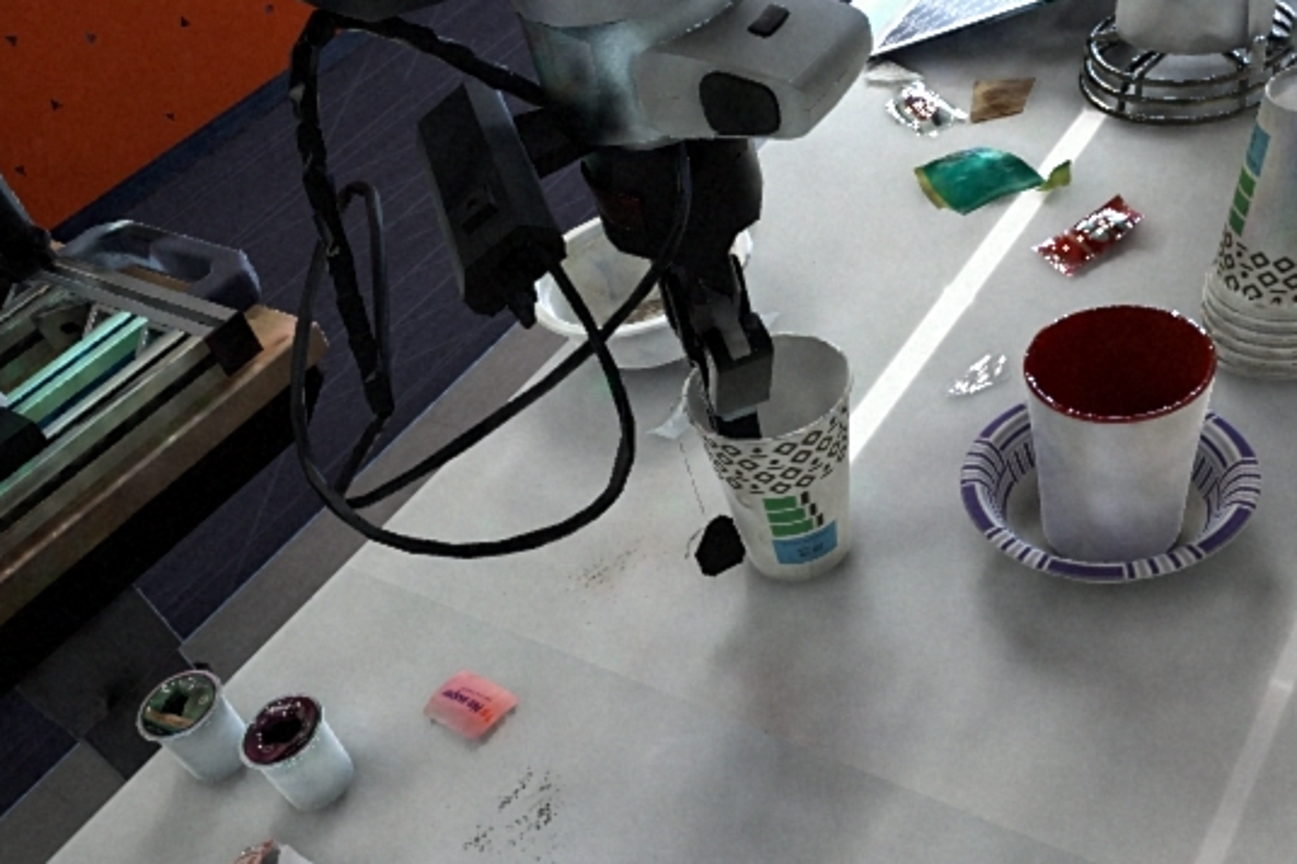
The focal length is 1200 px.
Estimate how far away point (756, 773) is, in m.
0.596
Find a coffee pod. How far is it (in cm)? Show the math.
Position in the image: (194, 717)
Edge pixels: (164, 680), (220, 779)
Size in the image = √((220 - 164)² + (779 - 680)²) = 114 px
True size ≈ 6.1 cm
Distance from the camera = focal length × true size / size in the image = 1200 × 6.1 / 114 = 64.2 cm
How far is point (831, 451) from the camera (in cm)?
60.9
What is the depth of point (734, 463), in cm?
60.5
